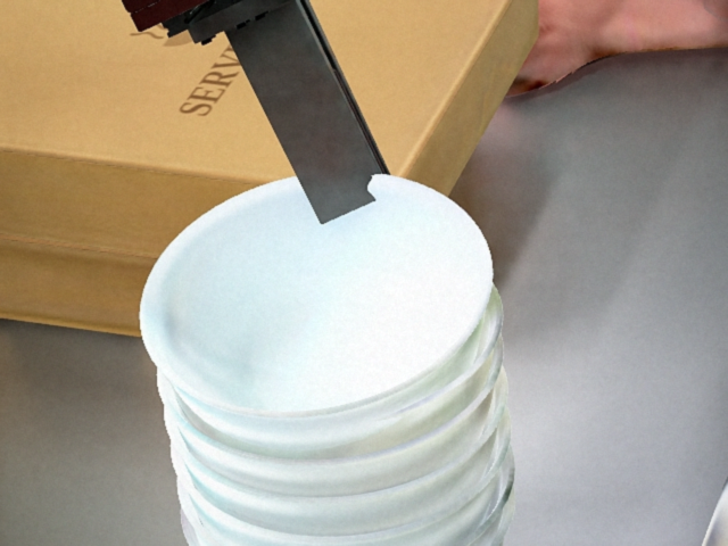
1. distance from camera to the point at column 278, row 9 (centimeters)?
approximately 81.7 cm
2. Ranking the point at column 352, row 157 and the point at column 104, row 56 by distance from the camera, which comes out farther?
the point at column 104, row 56
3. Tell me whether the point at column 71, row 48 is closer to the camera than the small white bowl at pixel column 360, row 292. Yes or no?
no
